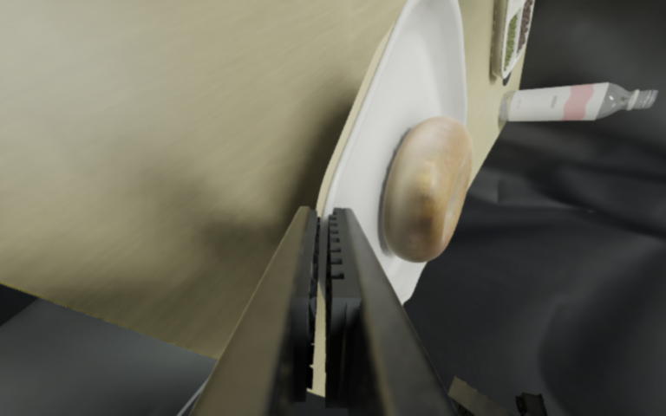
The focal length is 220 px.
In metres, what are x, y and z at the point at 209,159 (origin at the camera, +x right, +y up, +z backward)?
(-0.060, 0.023, -0.106)

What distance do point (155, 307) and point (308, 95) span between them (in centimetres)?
14.0

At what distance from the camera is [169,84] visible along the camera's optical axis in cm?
8.9

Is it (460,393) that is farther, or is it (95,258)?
(460,393)

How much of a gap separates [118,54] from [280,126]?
0.068m

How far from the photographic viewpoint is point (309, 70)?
0.433 ft

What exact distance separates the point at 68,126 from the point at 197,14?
0.209ft

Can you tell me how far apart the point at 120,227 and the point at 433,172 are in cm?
13.1

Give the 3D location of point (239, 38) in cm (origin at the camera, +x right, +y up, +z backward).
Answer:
(-4.4, 7.9, -10.2)

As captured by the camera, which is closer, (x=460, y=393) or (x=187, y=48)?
(x=187, y=48)

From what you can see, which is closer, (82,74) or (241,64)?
(82,74)

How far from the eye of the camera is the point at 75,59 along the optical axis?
0.234 feet

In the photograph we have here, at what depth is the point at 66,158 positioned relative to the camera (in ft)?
0.246

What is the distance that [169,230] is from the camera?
0.102m

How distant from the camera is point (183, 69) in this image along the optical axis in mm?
91

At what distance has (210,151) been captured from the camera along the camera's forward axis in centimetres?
10.5

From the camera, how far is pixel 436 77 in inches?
4.89
